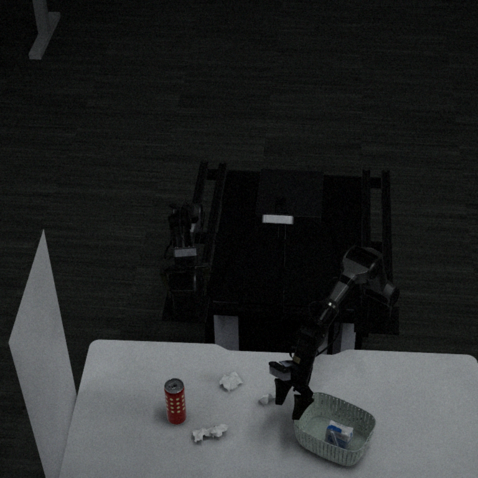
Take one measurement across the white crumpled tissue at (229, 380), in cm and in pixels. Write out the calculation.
Actual size ≈ 5.9 cm
Edges: (224, 373), (235, 388)
Size in pixels = √((235 - 224)² + (388 - 373)²) = 19 px
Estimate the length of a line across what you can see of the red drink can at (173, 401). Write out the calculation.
Actual size ≈ 5.6 cm
Edges: (165, 402), (185, 400)
Size in pixels = √((185 - 165)² + (402 - 400)²) = 20 px
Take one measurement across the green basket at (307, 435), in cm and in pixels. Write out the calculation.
Actual size ≈ 17.0 cm
Edges: (319, 455), (346, 401)
Size in pixels = √((346 - 319)² + (455 - 401)²) = 60 px
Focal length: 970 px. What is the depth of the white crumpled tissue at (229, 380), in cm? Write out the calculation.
Distance from the camera = focal length · actual size / size in pixels = 970 · 5.9 / 19 = 301.2 cm
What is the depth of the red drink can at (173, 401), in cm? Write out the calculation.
Distance from the camera = focal length · actual size / size in pixels = 970 · 5.6 / 20 = 271.6 cm
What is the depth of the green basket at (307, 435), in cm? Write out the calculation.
Distance from the camera = focal length · actual size / size in pixels = 970 · 17.0 / 60 = 274.8 cm
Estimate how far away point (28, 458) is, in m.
3.62
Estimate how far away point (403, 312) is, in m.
4.15
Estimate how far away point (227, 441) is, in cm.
276.4
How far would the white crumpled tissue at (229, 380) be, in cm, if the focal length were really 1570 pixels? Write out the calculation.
Distance from the camera = focal length · actual size / size in pixels = 1570 · 5.9 / 19 = 487.5 cm
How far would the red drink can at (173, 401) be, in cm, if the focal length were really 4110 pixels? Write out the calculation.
Distance from the camera = focal length · actual size / size in pixels = 4110 · 5.6 / 20 = 1150.8 cm
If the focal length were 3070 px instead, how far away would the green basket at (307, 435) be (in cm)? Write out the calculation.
Distance from the camera = focal length · actual size / size in pixels = 3070 · 17.0 / 60 = 869.8 cm
